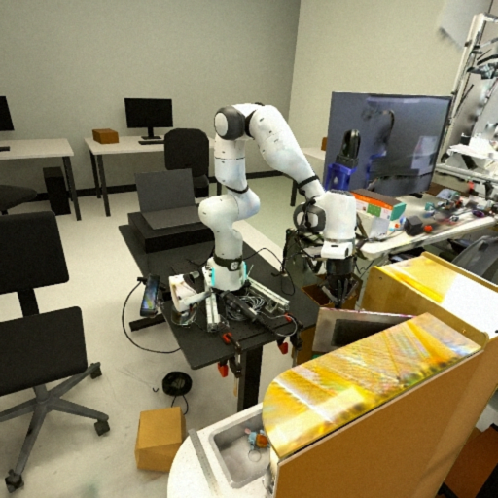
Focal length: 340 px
Tell me the width of the laptop in the real world.
=> 0.33 metres or so.
Can you tell how far the office chair at (28, 346) is from the camera?
=> I'd estimate 1.47 metres.
